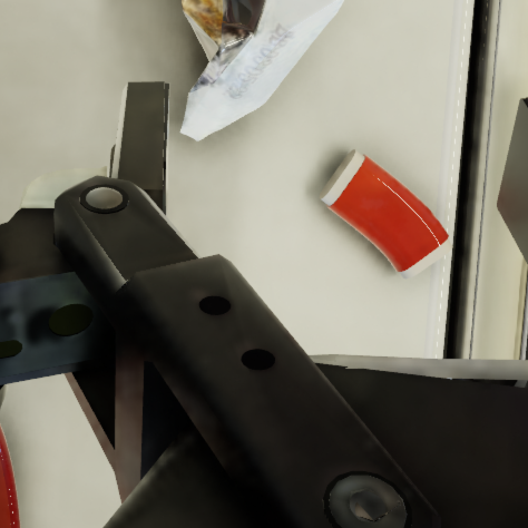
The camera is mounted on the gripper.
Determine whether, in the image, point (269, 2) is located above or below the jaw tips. above
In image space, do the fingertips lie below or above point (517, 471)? above
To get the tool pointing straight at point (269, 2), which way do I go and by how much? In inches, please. 0.3 inches to the left, 0.4 inches up
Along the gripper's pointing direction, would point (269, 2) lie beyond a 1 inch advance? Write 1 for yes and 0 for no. 1
